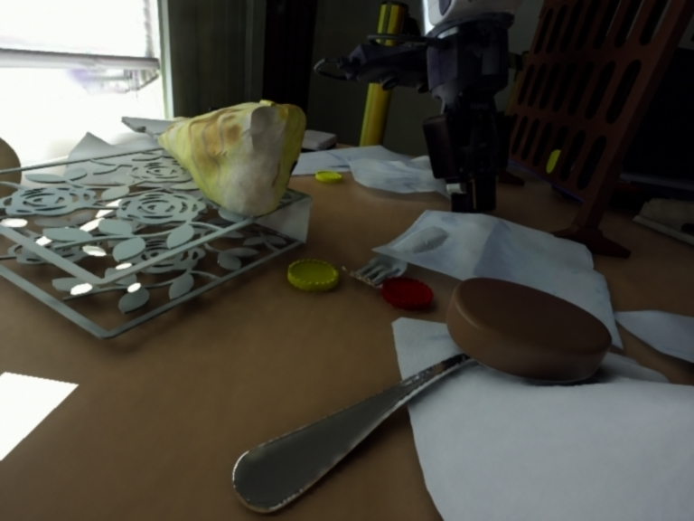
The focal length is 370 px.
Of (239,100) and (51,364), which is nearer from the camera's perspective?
(51,364)

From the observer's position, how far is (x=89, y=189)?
0.228 meters

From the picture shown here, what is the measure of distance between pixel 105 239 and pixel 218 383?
0.091 metres

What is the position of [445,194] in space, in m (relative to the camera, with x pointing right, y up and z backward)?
(0.120, 0.081, -0.458)

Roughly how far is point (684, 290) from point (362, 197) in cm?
30.5

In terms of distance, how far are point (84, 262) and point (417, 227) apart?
0.844ft

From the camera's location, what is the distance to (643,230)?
470mm

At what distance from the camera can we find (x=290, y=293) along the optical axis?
0.229 meters

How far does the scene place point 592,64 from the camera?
1.283 feet

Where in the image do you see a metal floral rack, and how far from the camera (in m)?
(293,214), 0.284 m

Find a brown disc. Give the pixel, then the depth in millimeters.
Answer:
[545, 320], 166 millimeters

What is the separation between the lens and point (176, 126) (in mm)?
241

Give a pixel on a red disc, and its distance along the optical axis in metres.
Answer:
(393,289), 0.241 metres

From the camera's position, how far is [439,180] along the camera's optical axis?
19.11 inches

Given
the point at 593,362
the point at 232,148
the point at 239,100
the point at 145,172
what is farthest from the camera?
the point at 239,100

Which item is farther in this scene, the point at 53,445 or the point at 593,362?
the point at 593,362

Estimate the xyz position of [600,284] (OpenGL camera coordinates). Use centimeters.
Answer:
(19.4, -1.8, -28.6)

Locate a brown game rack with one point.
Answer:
[561,47]

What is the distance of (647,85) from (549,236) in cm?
14.0

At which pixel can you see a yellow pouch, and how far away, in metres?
(248, 152), 0.192 metres

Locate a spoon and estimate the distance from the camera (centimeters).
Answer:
(254, 486), 12.0 centimeters

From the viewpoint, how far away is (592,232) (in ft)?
1.161

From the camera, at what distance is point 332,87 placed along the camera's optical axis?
6.911 feet
